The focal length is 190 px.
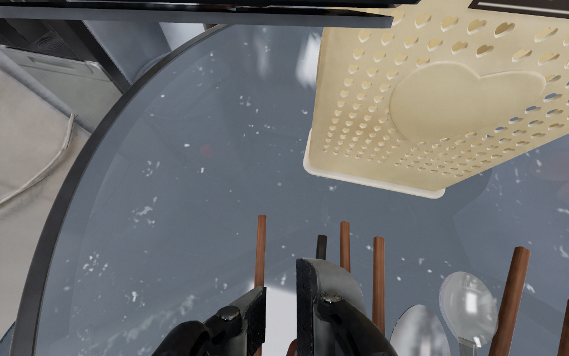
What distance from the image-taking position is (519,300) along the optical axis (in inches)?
5.42

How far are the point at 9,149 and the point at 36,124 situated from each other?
10.8cm

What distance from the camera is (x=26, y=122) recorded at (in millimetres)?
626

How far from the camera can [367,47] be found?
0.082 meters

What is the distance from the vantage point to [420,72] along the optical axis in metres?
0.085

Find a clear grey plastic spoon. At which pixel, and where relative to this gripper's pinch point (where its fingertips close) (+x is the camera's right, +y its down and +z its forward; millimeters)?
[465,300], offset (135, 18, 26)

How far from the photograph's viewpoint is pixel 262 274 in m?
0.143

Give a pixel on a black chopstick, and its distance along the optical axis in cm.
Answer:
(319,250), 15.2 cm

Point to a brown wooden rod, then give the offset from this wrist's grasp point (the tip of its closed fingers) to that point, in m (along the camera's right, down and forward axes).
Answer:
[260, 243], offset (-0.017, -0.019, 0.039)

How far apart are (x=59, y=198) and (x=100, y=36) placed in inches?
23.26

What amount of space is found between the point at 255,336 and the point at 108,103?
882mm

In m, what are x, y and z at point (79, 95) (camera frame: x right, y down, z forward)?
(-0.697, -0.279, 0.650)

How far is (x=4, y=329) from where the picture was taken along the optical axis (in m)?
0.677

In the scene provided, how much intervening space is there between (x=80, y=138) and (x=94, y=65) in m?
0.437

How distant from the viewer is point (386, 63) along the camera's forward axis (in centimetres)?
8.6

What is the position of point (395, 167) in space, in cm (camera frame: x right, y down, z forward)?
(9.2, -0.9, 15.8)

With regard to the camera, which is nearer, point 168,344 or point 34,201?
point 168,344

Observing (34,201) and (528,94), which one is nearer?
(528,94)

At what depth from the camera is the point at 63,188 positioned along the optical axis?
18.4cm
